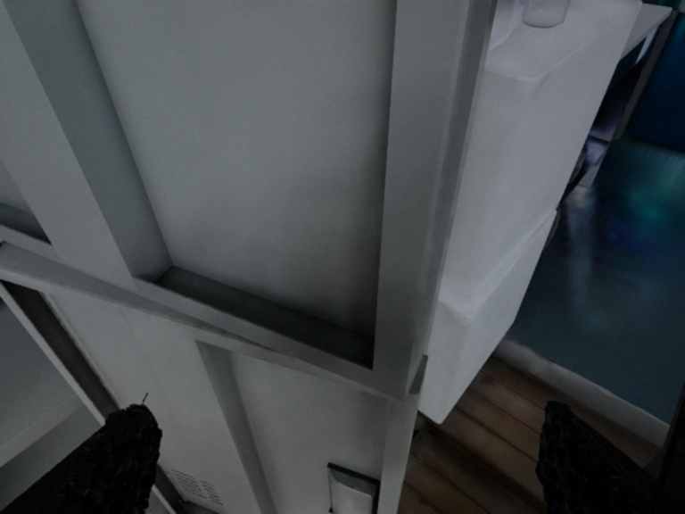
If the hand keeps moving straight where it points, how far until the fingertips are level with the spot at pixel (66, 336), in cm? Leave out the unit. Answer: 17.7
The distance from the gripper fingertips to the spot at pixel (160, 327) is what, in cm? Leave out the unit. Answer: 15.7
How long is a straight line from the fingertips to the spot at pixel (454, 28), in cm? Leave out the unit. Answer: 8.2
